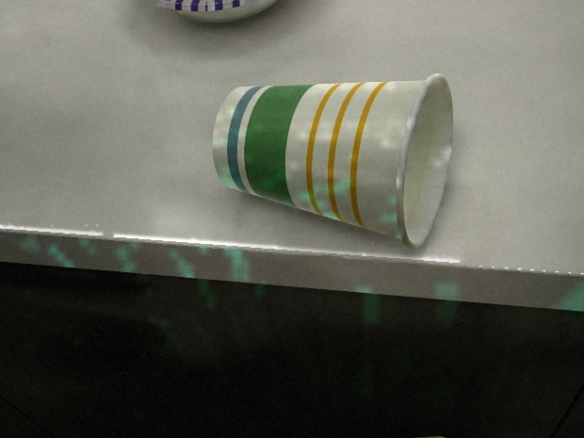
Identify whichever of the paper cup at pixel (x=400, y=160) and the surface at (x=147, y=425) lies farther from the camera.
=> I think the surface at (x=147, y=425).
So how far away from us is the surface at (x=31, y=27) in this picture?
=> Estimated at 524mm.
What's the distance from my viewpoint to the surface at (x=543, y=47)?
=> The camera is 444mm from the surface at (x=543, y=47).
